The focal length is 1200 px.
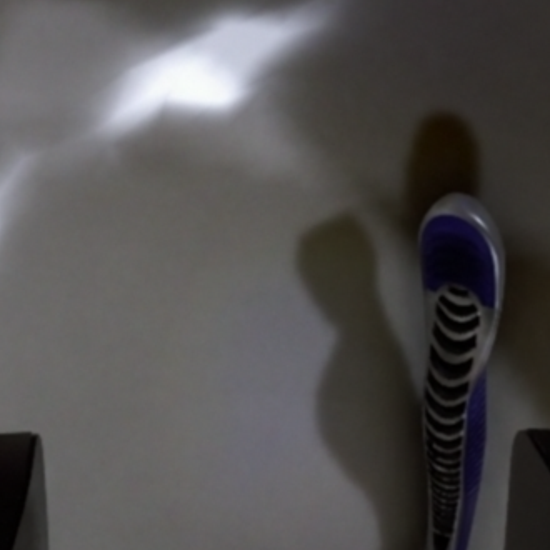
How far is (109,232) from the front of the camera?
0.761 feet

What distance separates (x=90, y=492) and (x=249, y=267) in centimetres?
6.7

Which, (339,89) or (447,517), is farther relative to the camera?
(447,517)

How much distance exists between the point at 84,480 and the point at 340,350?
0.211 ft

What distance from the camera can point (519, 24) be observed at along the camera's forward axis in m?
0.21

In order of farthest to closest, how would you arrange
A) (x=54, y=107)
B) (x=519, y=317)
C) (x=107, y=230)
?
(x=519, y=317) → (x=107, y=230) → (x=54, y=107)

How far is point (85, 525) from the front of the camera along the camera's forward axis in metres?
0.27

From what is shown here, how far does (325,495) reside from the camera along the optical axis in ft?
0.89

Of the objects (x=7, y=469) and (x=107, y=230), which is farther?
(x=107, y=230)

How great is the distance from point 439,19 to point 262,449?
105mm

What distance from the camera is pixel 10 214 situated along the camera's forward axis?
22.4 centimetres

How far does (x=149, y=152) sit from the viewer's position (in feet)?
0.73

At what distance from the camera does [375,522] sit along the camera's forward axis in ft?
0.90

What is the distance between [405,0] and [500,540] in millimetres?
136

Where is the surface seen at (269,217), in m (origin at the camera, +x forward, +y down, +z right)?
(0.236, -0.011, -0.001)

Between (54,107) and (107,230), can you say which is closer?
(54,107)

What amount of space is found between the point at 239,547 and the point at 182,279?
71 mm

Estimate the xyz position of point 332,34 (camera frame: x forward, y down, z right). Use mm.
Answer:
(211, -42, 10)

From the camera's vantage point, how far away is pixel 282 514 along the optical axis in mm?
273

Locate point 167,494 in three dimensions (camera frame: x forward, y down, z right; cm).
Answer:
(27.0, 4.9, -2.4)

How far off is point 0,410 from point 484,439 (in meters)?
0.10

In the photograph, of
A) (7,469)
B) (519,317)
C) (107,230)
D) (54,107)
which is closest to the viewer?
(7,469)

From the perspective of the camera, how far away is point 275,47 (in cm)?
21.1
